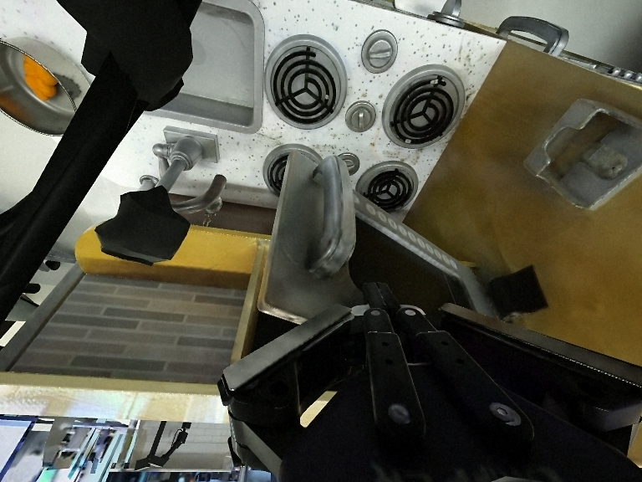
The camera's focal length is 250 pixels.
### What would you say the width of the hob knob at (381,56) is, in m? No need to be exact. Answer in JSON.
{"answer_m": 0.03}

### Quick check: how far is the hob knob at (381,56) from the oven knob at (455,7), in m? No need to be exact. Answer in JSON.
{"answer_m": 0.13}

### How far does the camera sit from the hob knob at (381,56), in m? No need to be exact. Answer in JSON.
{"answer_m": 0.37}

